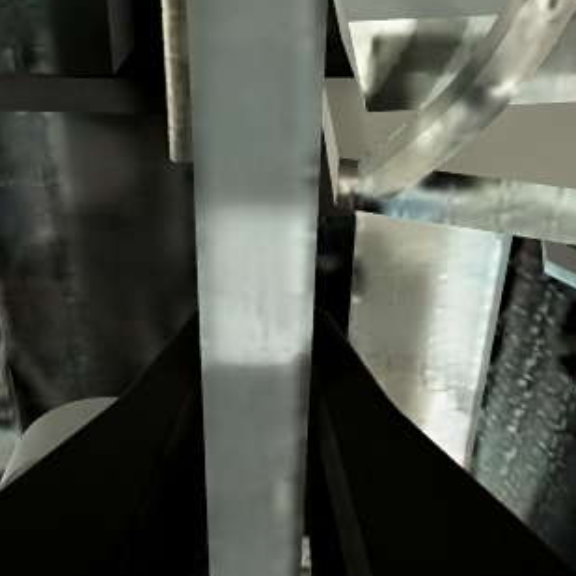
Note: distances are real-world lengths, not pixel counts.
* **Distance (pixel 552,17, pixel 539,146):** 58mm.
* **pixel 64,491 z distance from camera:** 63mm.
* **estimated depth of pixel 41,178:** 152mm.
* **viewer distance to pixel 539,146:** 130mm.
* **pixel 481,336 vs pixel 552,17 farther:** Pixel 481,336.
* **pixel 146,181 ↔ pixel 481,336 distance:** 84mm.
